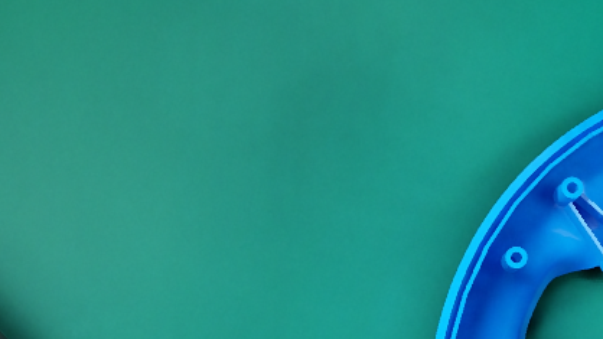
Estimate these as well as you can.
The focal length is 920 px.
The z-distance from the camera to pixel [508, 286] is 20.1 cm.
Relative to the camera, pixel [535, 295] sits at a depth of 20.6 cm.
The distance from the camera to pixel [602, 162] is 20.1 cm.
The segment joining pixel [535, 258] and pixel [482, 279] has a length of 1.4 cm.
The estimated depth of pixel [482, 279] from the camera is 19.8 cm.
The distance from the camera to pixel [535, 258] is 20.2 cm.
The z-distance from the camera to pixel [530, 266] is 20.2 cm.
